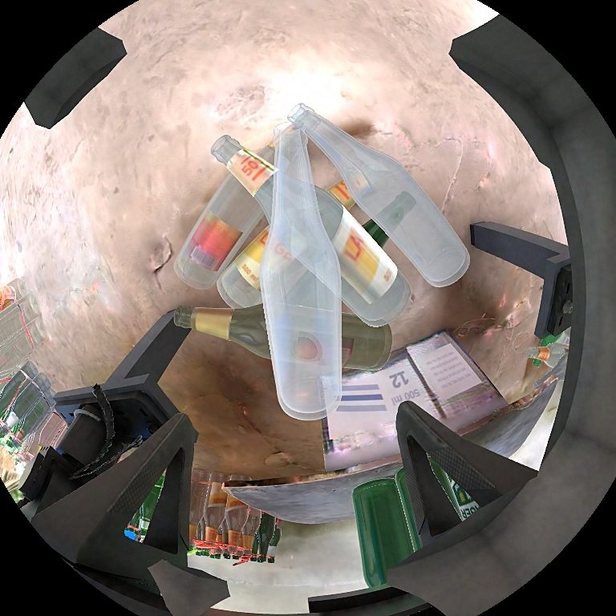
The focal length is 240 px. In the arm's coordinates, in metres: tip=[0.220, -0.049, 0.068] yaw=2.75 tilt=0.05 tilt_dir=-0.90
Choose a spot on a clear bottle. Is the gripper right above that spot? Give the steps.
Clear bottle: at (308, 322)
Spot straight below the gripper: (294, 313)
Gap right in the picture: about 0.011 m
Gap up in the picture: about -0.007 m
Picture right, in the arm's axes = (cos(yaw), sin(yaw)) = (cos(2.75), sin(2.75)) = (-0.924, 0.382)
Picture up, in the arm's axes = (-sin(yaw), cos(yaw)) = (-0.382, -0.924)
Move = gap right * picture right + gap up * picture up = 0.011 * (-0.924, 0.382) + (-0.007) * (-0.382, -0.924) = (-0.007, 0.011) m
Target = tip + move = (0.220, -0.049) + (-0.007, 0.011) = (0.213, -0.038) m
Length of the move = sqrt((-0.007)^2 + 0.011^2) = 0.013 m
Lined up (within 0.02 m)? 0.013 < 0.02, so yes
